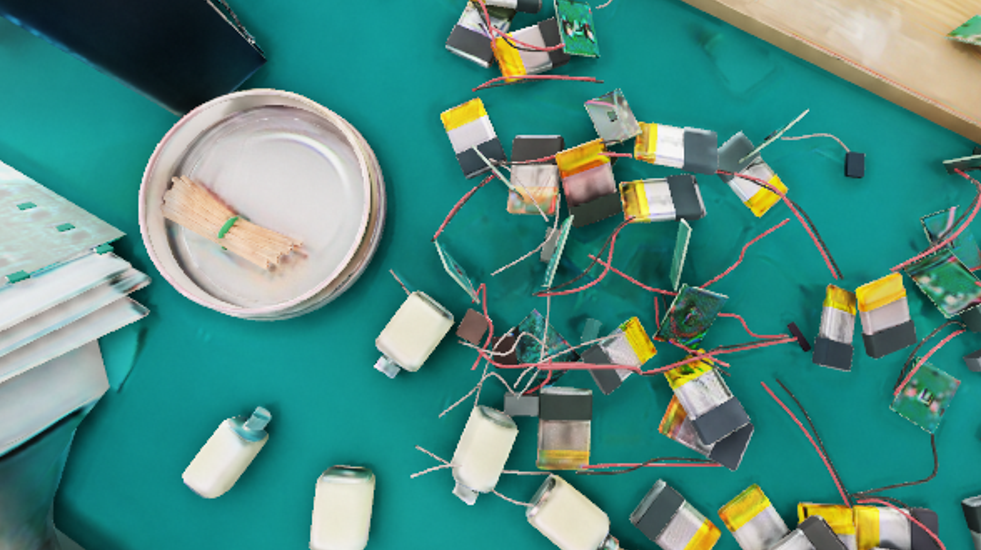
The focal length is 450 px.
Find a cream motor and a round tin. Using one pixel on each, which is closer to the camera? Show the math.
Cream motor: at (351, 532), depth ~ 16.4 cm
Round tin: at (244, 185), depth ~ 18.6 cm
Compare the depths: 16.4 < 18.6
Closer to the camera: cream motor
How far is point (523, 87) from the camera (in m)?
0.194
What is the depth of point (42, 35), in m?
0.129
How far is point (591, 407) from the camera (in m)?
0.175
